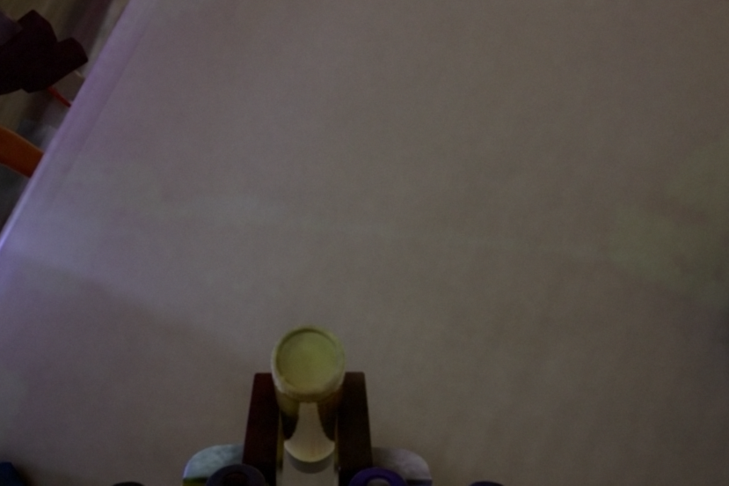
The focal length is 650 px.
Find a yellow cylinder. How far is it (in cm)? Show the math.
Position in the image: (309, 378)
Edges: (275, 393), (342, 393)
Size in pixels = 342 - 275 = 67 px
Real size ~ 1.5 cm
Depth = focal length * real size / size in pixels = 650 * 1.5 / 67 = 14.6 cm
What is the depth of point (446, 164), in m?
0.29
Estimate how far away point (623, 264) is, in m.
0.25
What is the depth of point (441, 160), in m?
0.29
